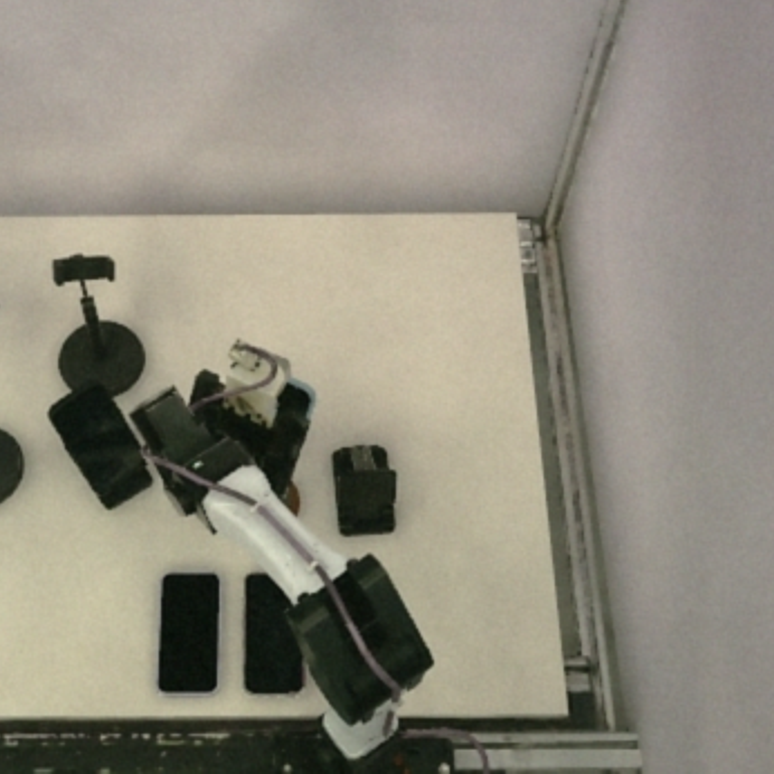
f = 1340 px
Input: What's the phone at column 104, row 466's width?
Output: 0.07 meters.
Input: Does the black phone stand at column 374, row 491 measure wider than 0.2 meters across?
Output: No.
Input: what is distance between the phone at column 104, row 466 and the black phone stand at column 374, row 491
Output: 0.33 meters.
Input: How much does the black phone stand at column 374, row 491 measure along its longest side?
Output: 0.11 meters.
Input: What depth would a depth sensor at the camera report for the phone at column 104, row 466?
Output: 1.62 meters.
